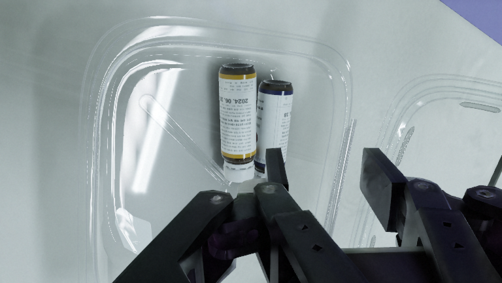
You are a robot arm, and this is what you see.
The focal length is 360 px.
What's the distance between the clear plastic spoon at (190, 148) and the bottle at (233, 105), in cm? Answer in a sentence. The distance is about 4.4 cm.
I need the length of the bottle at (233, 105). Answer in cm. Tell me briefly. 6.6 cm.
From this photo, how wide is the bottle at (233, 105), in cm? Tell me briefly. Close to 2.3 cm.
